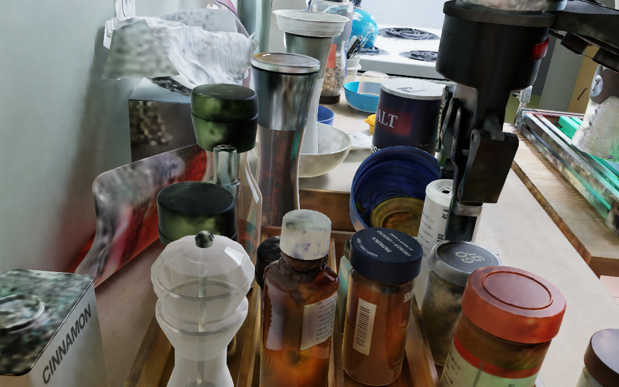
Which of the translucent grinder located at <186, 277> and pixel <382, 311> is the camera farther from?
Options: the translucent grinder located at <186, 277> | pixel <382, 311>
pixel <382, 311>
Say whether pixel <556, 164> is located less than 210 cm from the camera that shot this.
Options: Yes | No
Yes
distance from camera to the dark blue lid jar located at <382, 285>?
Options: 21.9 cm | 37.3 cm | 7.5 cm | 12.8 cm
37.3 cm
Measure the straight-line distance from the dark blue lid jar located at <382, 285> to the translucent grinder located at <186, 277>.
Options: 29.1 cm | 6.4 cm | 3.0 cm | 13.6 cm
13.6 cm
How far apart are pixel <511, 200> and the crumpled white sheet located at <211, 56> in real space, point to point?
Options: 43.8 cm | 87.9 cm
43.8 cm
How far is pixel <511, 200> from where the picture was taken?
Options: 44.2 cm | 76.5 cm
76.5 cm
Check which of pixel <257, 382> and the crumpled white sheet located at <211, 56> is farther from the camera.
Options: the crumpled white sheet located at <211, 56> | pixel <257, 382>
the crumpled white sheet located at <211, 56>
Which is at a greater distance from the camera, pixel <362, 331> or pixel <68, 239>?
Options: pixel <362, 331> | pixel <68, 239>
pixel <68, 239>
